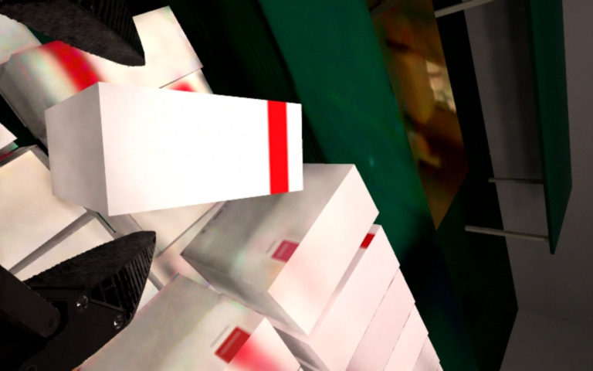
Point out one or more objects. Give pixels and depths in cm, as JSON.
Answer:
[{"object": "white cardboard box", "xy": [252, 154], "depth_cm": 21.9}]

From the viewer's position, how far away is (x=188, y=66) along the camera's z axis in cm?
32.8

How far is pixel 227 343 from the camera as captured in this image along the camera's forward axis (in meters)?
0.234

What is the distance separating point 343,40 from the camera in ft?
2.953

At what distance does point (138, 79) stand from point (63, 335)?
243mm

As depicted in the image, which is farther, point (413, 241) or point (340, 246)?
point (413, 241)

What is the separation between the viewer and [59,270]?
0.435 ft

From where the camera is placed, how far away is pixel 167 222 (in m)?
0.321

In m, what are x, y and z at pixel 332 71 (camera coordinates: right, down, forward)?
(0.091, -0.287, 0.877)

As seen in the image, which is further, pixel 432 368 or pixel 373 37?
pixel 373 37

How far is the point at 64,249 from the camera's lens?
0.266 metres

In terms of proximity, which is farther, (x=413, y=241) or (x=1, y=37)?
(x=413, y=241)

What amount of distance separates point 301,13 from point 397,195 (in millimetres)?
633

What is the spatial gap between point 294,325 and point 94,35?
227 mm

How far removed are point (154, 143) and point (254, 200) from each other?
17.0cm

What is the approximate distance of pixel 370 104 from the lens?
1.001 meters

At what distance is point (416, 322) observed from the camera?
0.402 m

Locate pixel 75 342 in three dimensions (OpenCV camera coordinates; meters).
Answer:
(-0.071, 0.050, 0.112)
